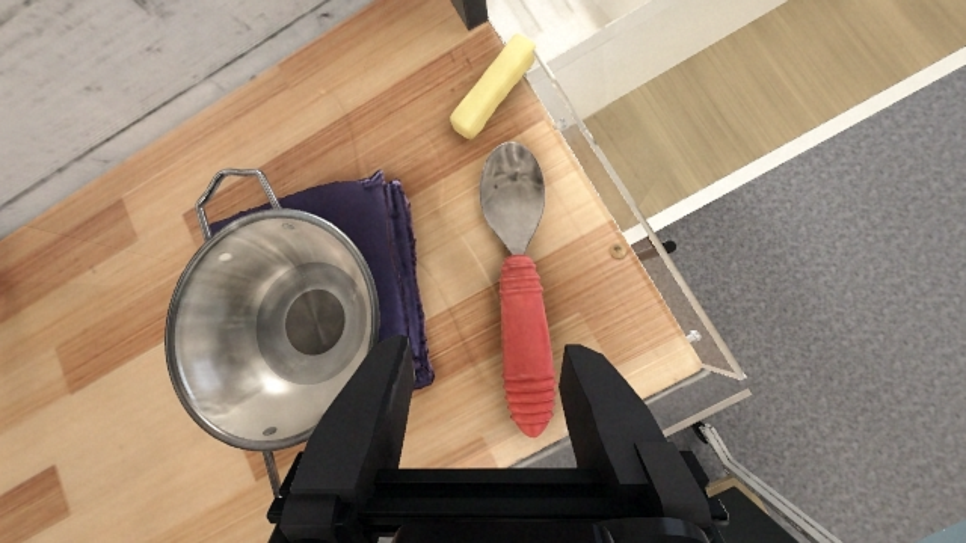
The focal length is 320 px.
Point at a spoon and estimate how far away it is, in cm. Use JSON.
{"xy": [516, 189], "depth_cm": 15.9}
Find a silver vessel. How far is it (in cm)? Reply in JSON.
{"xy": [308, 302], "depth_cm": 16.0}
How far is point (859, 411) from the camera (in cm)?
65.0
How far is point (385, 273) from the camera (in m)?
0.15
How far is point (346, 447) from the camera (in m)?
0.07
